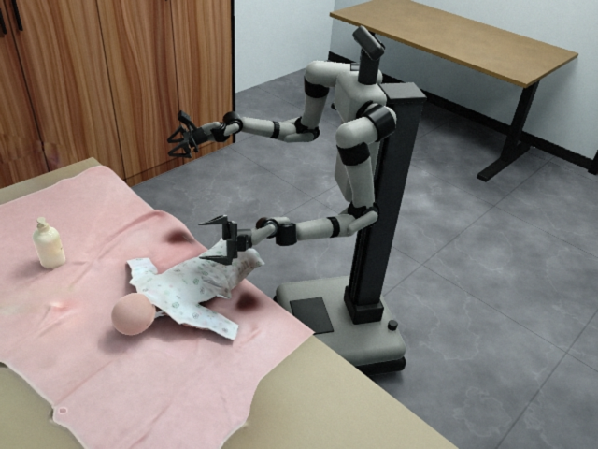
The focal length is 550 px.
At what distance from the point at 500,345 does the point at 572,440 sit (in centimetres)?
48.9

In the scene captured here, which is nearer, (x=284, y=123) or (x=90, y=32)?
(x=284, y=123)

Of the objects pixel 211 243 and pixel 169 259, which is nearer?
pixel 169 259

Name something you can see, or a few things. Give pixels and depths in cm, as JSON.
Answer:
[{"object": "baby doll", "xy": [173, 287], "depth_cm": 155.5}, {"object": "cream pump bottle", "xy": [49, 259], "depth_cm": 167.3}]

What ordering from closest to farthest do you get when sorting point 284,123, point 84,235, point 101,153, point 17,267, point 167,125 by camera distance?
1. point 17,267
2. point 84,235
3. point 284,123
4. point 101,153
5. point 167,125

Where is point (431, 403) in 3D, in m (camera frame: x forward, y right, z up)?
(2.268, 0.549, -0.743)

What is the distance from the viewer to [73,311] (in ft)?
5.165

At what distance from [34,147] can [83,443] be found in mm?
1918

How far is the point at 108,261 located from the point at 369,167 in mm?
873

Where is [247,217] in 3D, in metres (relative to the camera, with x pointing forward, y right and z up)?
(3.161, -0.300, 0.041)

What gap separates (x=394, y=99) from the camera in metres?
1.698

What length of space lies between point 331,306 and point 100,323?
1.105 m

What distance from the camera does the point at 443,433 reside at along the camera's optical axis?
216.5 cm

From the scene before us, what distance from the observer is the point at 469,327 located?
2.607 meters

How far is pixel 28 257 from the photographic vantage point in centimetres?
173.1

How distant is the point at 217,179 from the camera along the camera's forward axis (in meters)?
3.446

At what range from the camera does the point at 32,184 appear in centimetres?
200.1

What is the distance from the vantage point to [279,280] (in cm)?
277.8
